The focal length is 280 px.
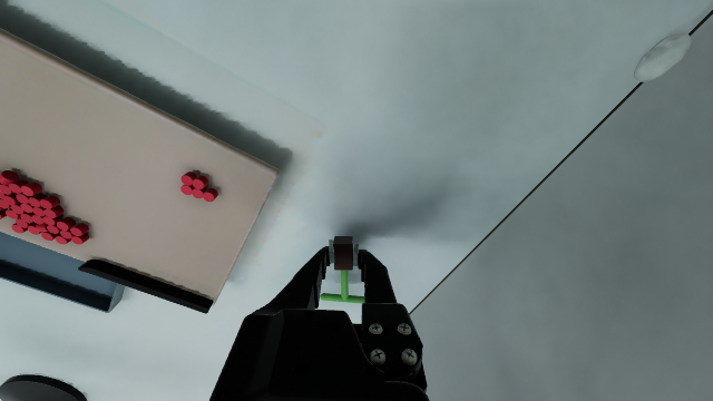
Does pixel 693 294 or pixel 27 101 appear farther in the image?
pixel 27 101

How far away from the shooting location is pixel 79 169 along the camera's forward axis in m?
0.145

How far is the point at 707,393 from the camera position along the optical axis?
8.1 cm

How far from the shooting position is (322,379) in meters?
0.079

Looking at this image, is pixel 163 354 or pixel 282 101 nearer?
pixel 282 101

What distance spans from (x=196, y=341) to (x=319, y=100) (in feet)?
0.739

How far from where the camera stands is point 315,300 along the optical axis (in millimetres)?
141

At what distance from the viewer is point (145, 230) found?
16.2cm

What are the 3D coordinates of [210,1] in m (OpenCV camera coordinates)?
(-0.066, -0.089, 0.126)

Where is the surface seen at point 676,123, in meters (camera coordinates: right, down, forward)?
(0.137, -0.033, 0.120)

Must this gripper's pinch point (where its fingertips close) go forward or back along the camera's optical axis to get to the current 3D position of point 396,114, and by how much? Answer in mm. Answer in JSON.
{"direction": "back", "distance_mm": 27}

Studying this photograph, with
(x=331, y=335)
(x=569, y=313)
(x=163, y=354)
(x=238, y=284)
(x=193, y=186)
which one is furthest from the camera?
(x=163, y=354)

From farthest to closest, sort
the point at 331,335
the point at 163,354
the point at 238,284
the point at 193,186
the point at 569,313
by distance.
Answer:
the point at 163,354, the point at 238,284, the point at 193,186, the point at 569,313, the point at 331,335

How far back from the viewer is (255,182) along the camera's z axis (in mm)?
149

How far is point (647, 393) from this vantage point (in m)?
0.092

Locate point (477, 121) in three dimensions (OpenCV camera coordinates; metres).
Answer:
(0.066, -0.043, 0.152)

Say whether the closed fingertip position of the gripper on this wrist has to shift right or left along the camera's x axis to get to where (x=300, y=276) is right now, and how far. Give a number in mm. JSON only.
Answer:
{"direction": "left", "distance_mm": 31}

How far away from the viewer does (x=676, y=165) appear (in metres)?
0.113

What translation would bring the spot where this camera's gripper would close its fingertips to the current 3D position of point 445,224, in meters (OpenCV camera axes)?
(0.055, -0.015, 0.007)

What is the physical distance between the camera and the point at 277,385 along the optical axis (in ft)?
0.254

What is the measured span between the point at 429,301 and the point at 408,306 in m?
0.020

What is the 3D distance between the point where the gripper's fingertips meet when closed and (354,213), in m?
0.023

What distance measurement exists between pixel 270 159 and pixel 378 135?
0.063 metres

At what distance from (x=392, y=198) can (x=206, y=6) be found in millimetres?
134

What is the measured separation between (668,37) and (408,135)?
0.128 meters

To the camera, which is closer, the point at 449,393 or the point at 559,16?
the point at 559,16

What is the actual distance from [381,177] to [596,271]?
4.30 inches
